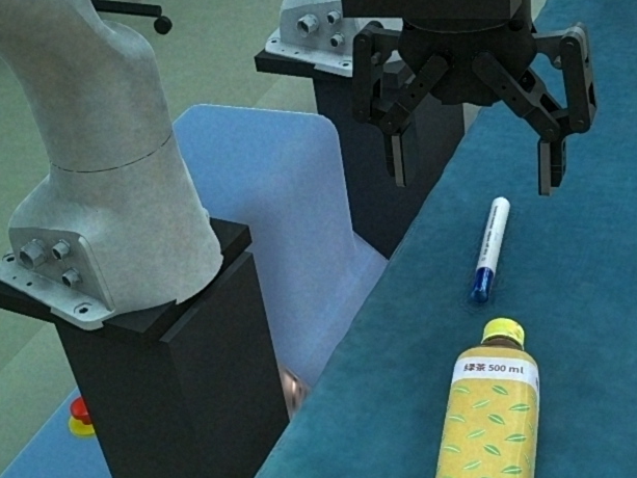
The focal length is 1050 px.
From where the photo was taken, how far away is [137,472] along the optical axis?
107.7 centimetres

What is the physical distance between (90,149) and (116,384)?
0.26 meters

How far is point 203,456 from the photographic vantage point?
998mm

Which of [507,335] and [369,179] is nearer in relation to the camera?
[507,335]

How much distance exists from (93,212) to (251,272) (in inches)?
7.40

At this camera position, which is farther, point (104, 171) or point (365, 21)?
point (365, 21)

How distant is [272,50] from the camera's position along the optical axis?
1.34 meters

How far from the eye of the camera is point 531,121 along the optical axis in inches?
24.32

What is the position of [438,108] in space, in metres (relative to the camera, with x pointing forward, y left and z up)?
(1.336, -0.152, 0.166)

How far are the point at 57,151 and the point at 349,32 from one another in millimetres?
500

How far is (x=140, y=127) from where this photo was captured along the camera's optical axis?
2.821ft

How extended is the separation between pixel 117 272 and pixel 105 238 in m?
0.03

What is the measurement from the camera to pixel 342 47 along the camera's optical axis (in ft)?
4.20

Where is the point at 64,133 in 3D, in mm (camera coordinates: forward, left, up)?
(848, 204, 85)

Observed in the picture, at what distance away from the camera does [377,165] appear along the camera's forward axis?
1353 mm

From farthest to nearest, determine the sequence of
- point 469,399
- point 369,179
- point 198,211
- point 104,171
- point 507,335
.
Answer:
point 369,179
point 198,211
point 104,171
point 507,335
point 469,399

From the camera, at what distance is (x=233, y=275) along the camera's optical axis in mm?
988
